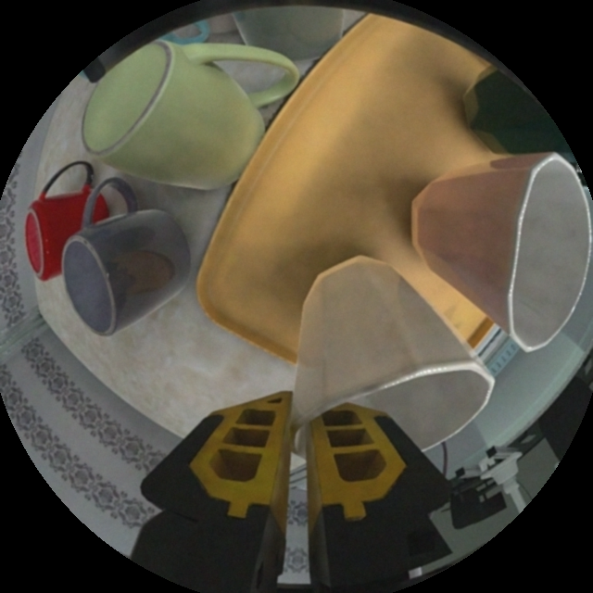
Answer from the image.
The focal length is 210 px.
In this picture, how far from the camera is the pink mug near x=524, y=274? Answer in cm. A rough figure will do. 8 cm
In this picture, how far from the camera is the white mug near x=411, y=380? Answer in cm. A rough figure will do. 11 cm
In this picture, how far from the camera is the purple gray mug near x=116, y=264? Answer in cm. A rough figure will do. 9 cm
In this picture, how far from the camera is pixel x=212, y=323? Answer in cm. A rough figure will do. 20 cm
In this picture, how far from the camera is the yellow green mug near x=153, y=107? Answer in cm. A rough figure will do. 4 cm
In this picture, how far from the camera is pixel x=209, y=256? Answer in cm. A rough figure will do. 15 cm
